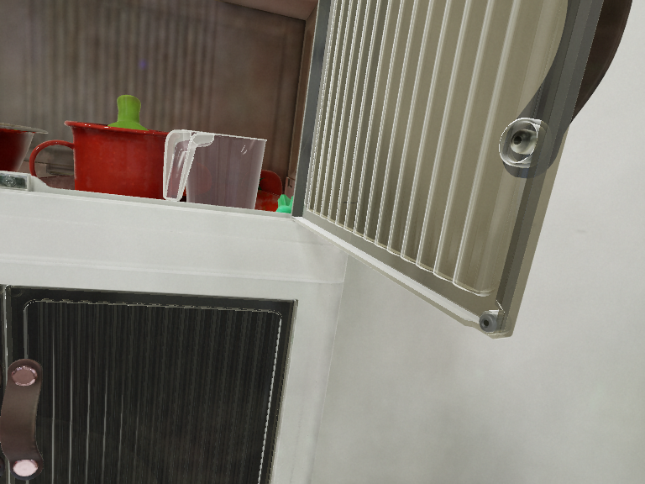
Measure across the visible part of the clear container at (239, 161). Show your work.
Actual size ≈ 9.3 cm
Edges: (163, 163), (260, 174)
Size in the image = √((260 − 163)² + (174 − 163)²) = 98 px
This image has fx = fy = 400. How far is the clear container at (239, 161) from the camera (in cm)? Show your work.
Depth = focal length × actual size / size in the image = 400 × 9.3 / 98 = 38.0 cm
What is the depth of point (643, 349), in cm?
57.9
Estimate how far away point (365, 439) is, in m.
0.67
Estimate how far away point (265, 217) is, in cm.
29.2
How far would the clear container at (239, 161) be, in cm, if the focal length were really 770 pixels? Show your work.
Depth = focal length × actual size / size in the image = 770 × 9.3 / 98 = 73.1 cm
